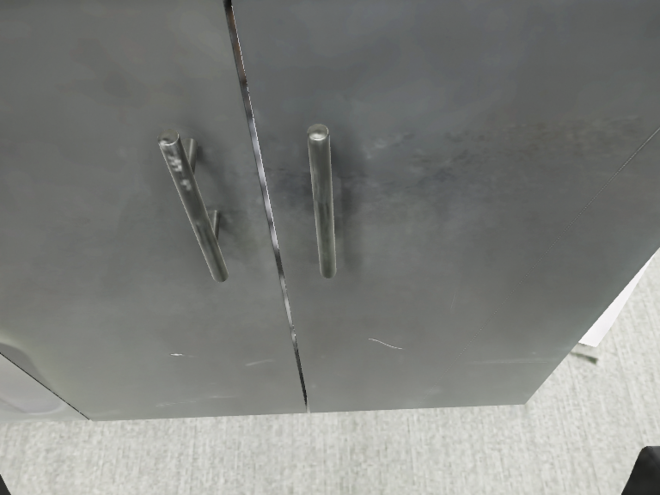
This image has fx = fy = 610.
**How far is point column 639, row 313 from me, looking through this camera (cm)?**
105.4 centimetres

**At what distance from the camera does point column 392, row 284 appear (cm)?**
53.9 centimetres

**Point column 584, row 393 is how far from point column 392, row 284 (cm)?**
60.6 centimetres

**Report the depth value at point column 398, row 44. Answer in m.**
0.310 metres

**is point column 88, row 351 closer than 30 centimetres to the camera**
No

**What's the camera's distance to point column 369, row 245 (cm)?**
48.0 centimetres

